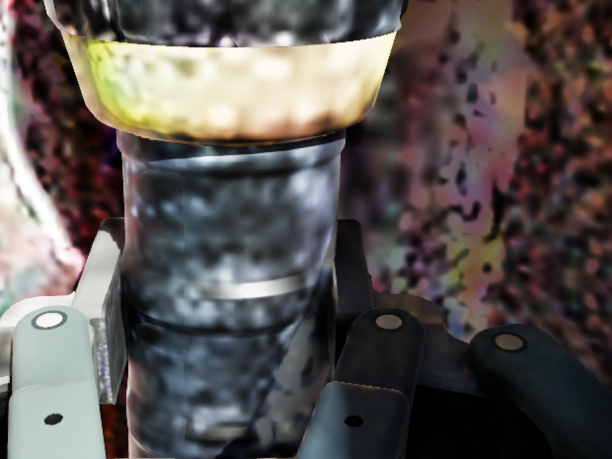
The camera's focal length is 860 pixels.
- is the surface at (486, 214) behind the surface at (190, 456) depth-wise
(yes/no)
= Yes
- the surface at (361, 187) further from lens than the surface at (306, 96)
(yes/no)
= Yes
- Determine the distance from the surface at (486, 214) to the surface at (306, 96). Answer in centimeters. Digits only.
= 7.3
- Measure the surface at (190, 456) to the surface at (361, 187), straight line. Answer in centimeters. Digits only.
= 6.8
- What's the distance to the surface at (403, 329) from the camera position? Answer in centimeters. Digits only.
= 13.9
- Depth to the surface at (141, 400), please. Answer in centimeters. Digits only.
= 16.6
- From where this photo was taken, how far away is the surface at (26, 122)? Answer in centimeters. Digits only.
= 18.1
- how far the surface at (141, 400) from the surface at (403, 329)
Answer in centimeters. Digits only.
= 5.7
